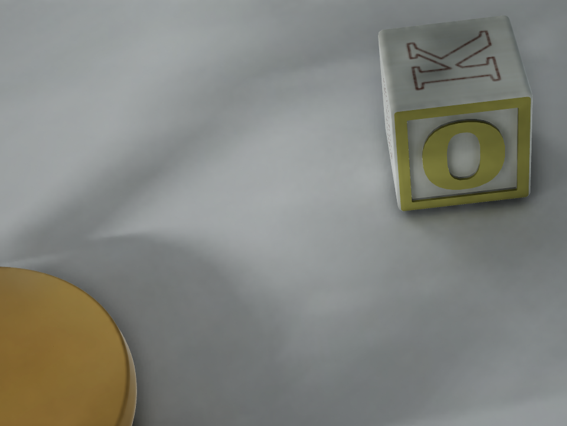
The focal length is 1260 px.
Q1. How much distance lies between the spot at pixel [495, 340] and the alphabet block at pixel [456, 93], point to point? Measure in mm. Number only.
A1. 53

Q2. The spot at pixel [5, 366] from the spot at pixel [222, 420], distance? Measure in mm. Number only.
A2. 44

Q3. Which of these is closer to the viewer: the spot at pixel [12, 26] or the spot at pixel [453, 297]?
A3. spot at pixel [453, 297]

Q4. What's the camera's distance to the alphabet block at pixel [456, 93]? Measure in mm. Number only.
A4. 267

